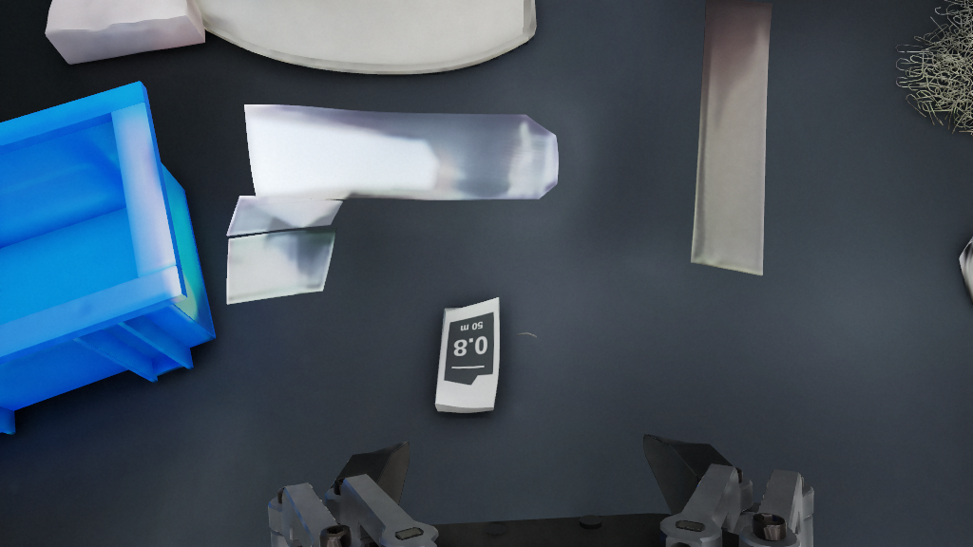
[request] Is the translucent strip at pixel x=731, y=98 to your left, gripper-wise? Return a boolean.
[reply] false
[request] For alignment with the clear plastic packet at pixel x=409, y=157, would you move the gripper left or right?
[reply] left
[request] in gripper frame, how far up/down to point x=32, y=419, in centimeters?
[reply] down by 1.8 cm
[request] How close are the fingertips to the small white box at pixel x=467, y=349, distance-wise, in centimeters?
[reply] approx. 9.4 cm
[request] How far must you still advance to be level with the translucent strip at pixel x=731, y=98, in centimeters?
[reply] approx. 17.5 cm
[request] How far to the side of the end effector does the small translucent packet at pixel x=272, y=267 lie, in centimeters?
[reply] left by 13.5 cm
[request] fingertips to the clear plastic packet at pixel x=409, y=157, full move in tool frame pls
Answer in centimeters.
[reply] left by 6.3 cm; up by 12.4 cm; forward by 15.8 cm
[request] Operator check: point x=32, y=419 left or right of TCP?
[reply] left
